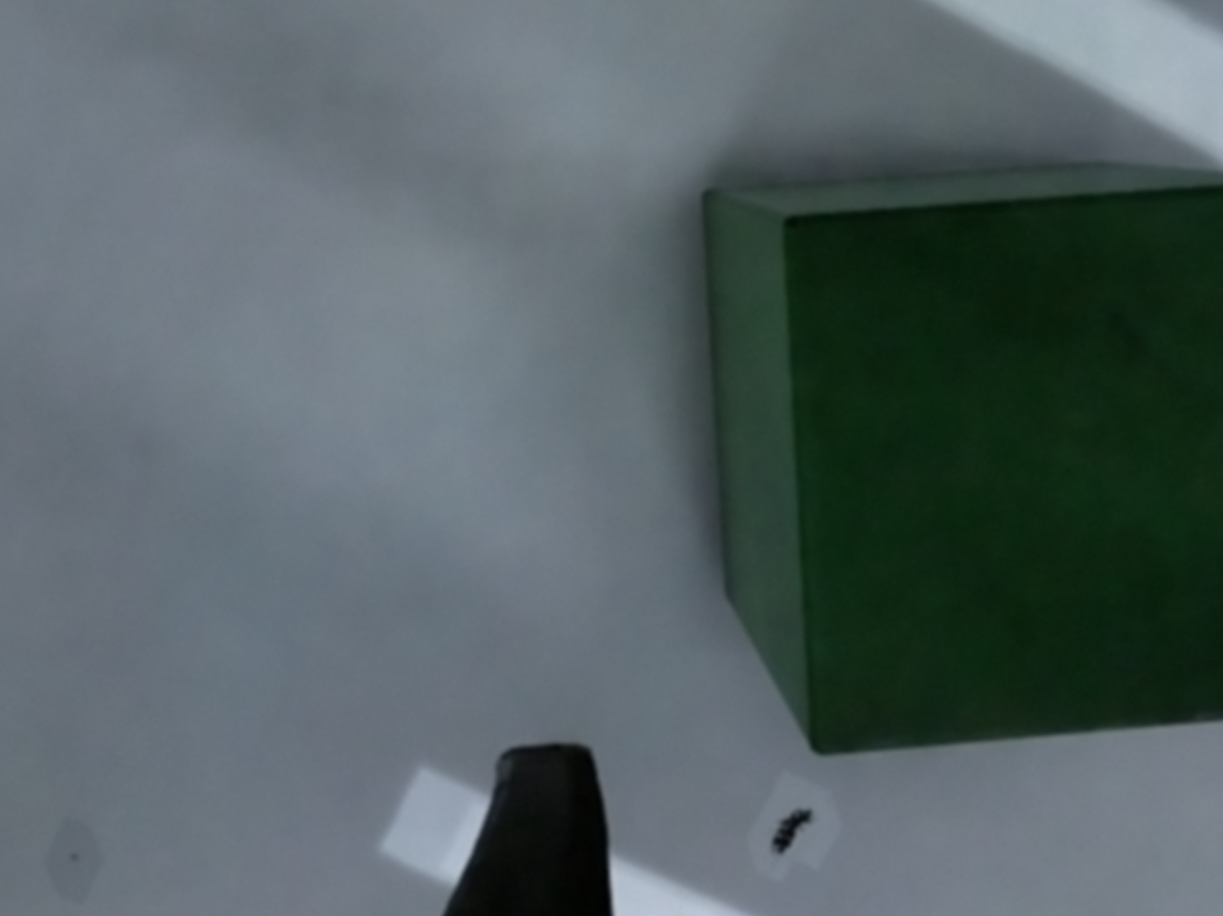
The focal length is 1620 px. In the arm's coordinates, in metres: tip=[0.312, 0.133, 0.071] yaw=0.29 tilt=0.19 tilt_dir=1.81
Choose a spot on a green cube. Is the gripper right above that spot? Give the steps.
Green cube: pixel (899, 392)
Going straight down, the gripper lands at: (991, 674)
Error right in the image ≈ -0.008 m
Error up in the image ≈ 0.027 m
Image right, in the arm's axes = (cos(yaw), sin(yaw)) = (cos(0.29), sin(0.29)) = (0.958, 0.286)
Image up, in the arm's axes = (-sin(yaw), cos(yaw)) = (-0.286, 0.958)
Move = error right × image right + error up × image up = -0.008 × (0.958, 0.286) + 0.027 × (-0.286, 0.958) = (-0.015, 0.024) m
Target = tip + move = (0.312, 0.133) + (-0.015, 0.024) = (0.297, 0.157) m
Length of the move = √((-0.015)² + 0.024²) = 0.028 m
Lined up (within 0.02 m)? 0.028 ≥ 0.02, so no
